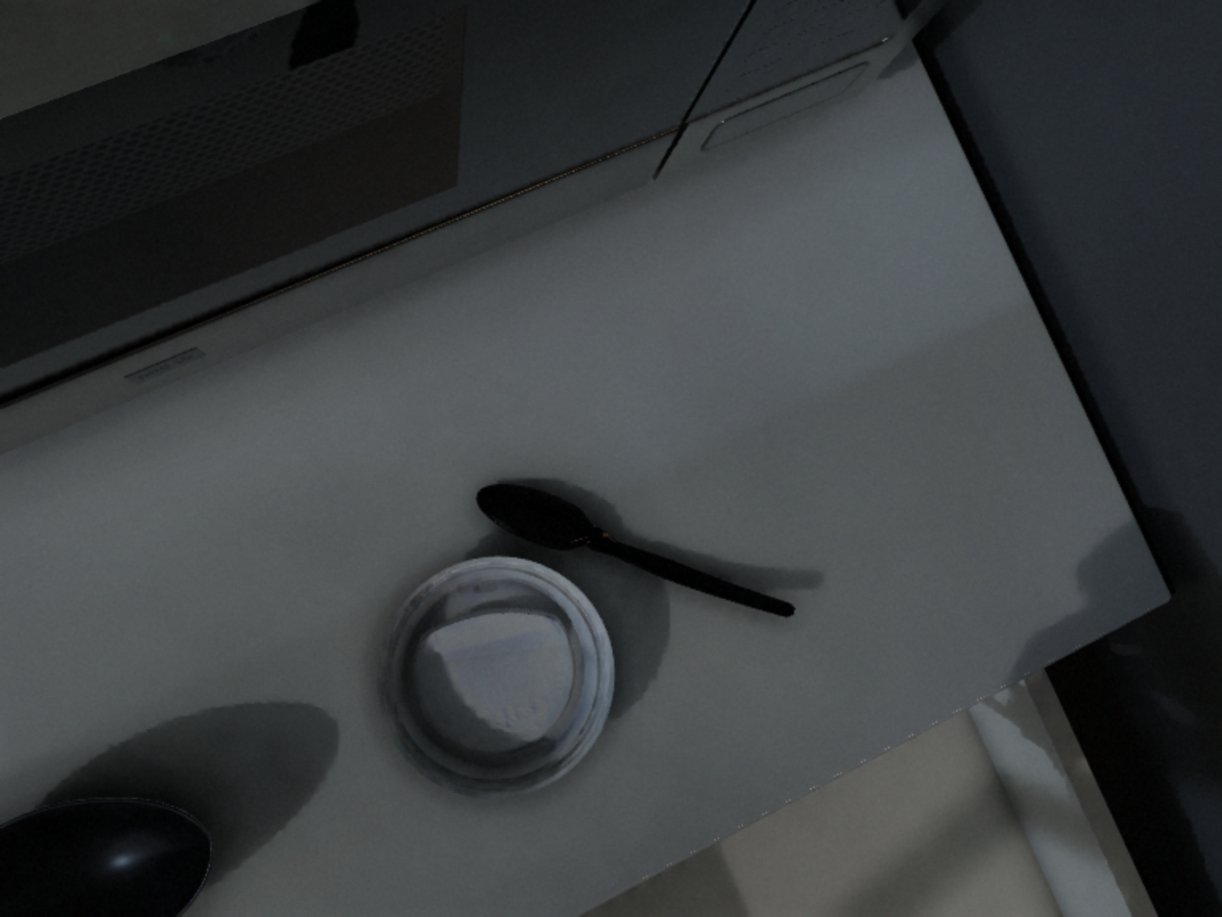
width of the small round container seen at (513, 680)? I need it in cm.
The true width of the small round container seen at (513, 680) is 9.3 centimetres.
